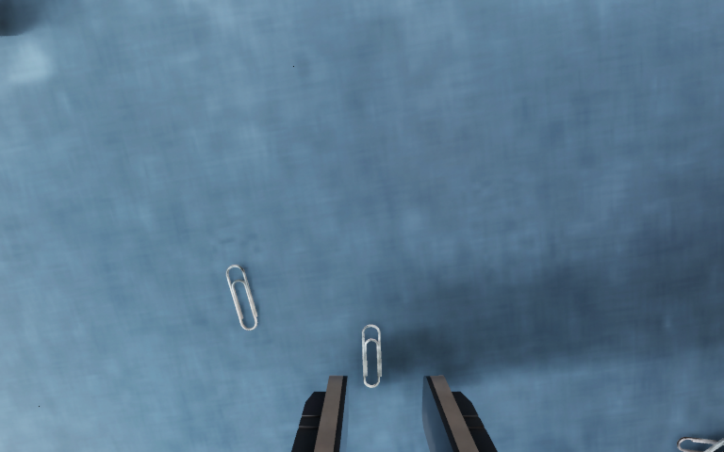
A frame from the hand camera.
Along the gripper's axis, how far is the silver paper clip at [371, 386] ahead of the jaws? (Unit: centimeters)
Something like 2 cm.

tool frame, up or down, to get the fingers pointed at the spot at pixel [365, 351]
The gripper should go up.

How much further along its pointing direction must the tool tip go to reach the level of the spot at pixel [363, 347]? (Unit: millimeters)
18 mm.

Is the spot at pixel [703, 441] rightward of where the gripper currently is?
yes

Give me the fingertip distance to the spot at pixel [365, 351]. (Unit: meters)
Estimated at 0.02 m.

